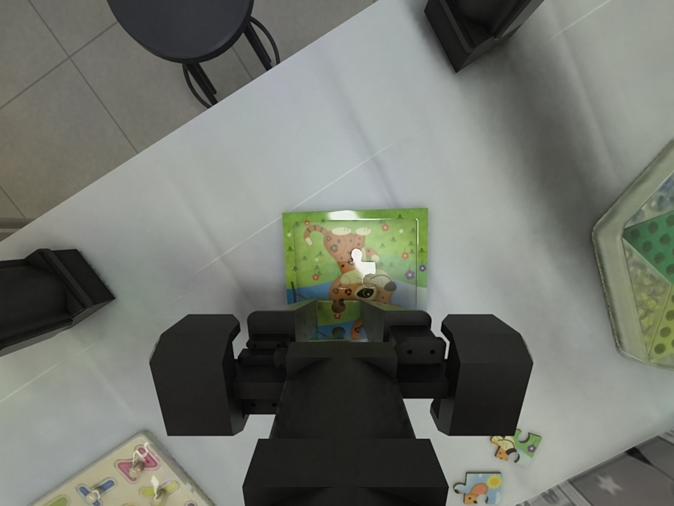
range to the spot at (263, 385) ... 4.0 inches
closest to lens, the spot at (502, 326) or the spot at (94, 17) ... the spot at (502, 326)
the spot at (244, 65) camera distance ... 34.0 inches
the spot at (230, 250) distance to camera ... 8.1 inches
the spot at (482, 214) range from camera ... 8.1 inches
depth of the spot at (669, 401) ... 9.1 inches
